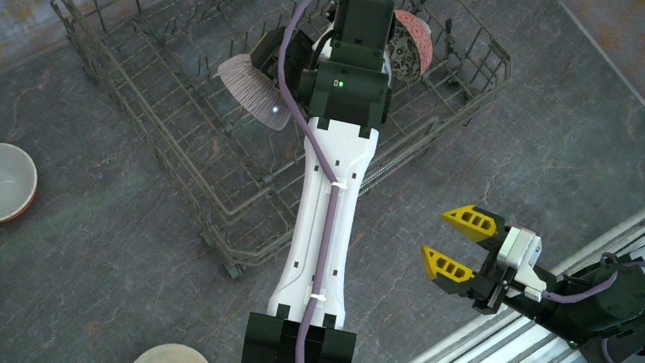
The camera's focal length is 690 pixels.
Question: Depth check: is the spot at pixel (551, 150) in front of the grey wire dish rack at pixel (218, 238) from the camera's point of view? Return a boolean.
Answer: false

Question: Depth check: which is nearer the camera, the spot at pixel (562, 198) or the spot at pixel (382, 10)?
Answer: the spot at pixel (382, 10)

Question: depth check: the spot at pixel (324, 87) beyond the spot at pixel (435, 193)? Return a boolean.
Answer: false

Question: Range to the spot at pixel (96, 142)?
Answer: approx. 104.8 cm

